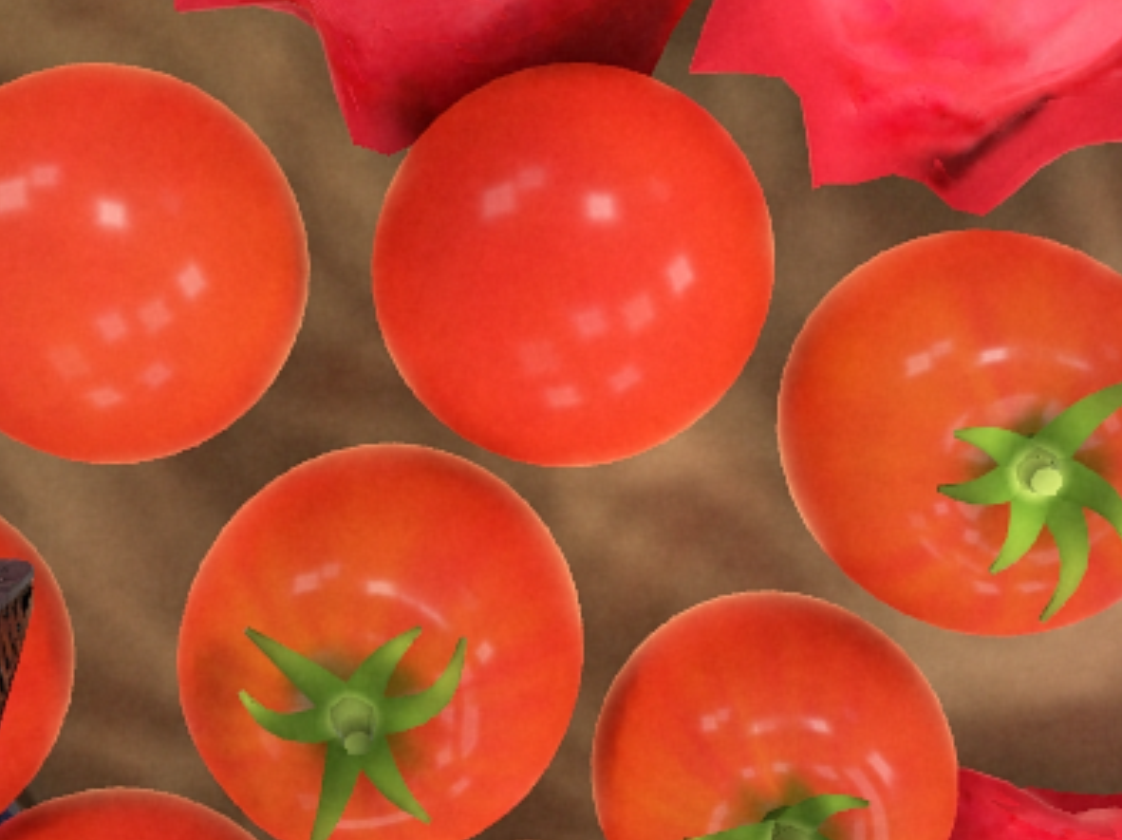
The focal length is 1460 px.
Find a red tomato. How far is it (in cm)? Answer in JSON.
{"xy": [121, 343], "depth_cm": 20.4}
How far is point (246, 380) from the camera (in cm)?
21.9
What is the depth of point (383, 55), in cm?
21.9
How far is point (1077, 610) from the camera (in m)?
0.207
